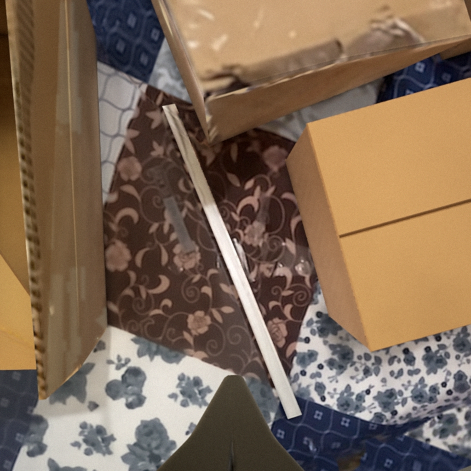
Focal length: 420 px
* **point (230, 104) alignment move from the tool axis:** Left 6 mm, up 55 mm
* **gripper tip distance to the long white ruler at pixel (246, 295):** 282 mm
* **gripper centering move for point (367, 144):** Right 83 mm, up 34 mm
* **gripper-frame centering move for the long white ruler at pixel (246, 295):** Right 8 mm, down 117 mm
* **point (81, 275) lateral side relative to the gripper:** Left
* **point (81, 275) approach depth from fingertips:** 154 mm
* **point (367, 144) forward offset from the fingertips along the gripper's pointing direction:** 188 mm
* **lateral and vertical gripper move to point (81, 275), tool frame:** Left 101 mm, down 44 mm
